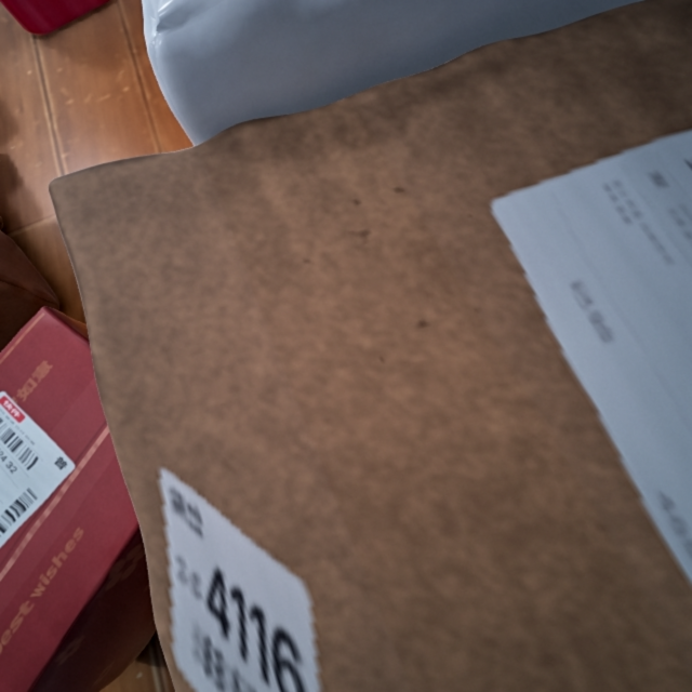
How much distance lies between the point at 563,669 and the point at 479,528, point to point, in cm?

3

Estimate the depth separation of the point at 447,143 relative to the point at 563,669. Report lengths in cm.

4

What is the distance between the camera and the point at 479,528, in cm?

10

